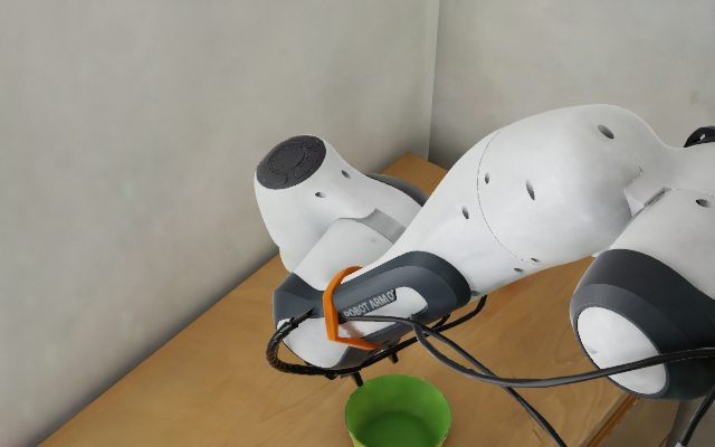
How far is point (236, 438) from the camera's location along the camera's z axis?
4.873 ft

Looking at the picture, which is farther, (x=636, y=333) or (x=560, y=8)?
(x=560, y=8)

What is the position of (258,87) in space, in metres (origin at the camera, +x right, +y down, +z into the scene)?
(-0.114, -0.156, 1.507)

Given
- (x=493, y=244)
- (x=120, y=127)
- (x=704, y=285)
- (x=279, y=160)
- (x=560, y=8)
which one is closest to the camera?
(x=704, y=285)

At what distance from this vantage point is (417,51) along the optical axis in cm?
177.5

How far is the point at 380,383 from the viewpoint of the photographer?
149.7 cm

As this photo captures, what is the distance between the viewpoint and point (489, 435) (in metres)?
1.494

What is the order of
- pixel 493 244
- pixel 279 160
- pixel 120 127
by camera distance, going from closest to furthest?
pixel 493 244, pixel 279 160, pixel 120 127

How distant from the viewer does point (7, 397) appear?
54.88 inches

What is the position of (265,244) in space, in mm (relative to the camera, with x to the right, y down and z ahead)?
(-118, 27, 1684)

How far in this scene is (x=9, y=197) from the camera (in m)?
1.252

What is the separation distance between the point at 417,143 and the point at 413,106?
7.9 centimetres

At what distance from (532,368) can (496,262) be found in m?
0.637

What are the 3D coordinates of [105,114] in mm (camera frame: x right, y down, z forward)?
(-251, -109, 1310)

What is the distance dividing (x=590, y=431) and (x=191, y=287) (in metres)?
0.502

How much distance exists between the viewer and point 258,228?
5.421 ft

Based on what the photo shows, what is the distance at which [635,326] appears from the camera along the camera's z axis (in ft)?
2.596

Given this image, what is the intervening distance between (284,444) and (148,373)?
19.7 centimetres

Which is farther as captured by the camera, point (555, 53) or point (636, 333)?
point (555, 53)

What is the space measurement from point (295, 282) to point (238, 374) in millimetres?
455

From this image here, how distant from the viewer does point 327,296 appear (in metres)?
1.078

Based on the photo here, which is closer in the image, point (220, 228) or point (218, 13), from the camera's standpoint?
point (218, 13)

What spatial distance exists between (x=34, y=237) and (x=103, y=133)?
12.4 centimetres
